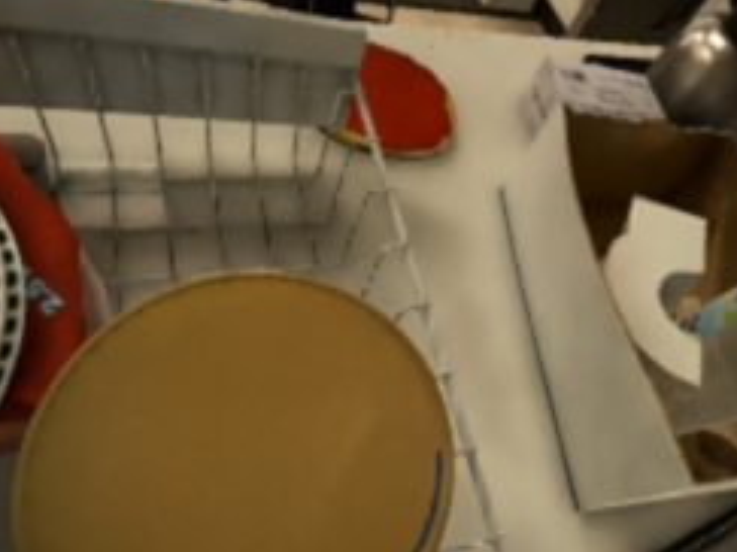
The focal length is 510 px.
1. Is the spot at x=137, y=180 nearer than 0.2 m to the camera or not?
No.
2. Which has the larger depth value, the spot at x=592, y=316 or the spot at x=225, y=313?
spot at x=592, y=316
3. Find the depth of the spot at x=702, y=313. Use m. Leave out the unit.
0.34
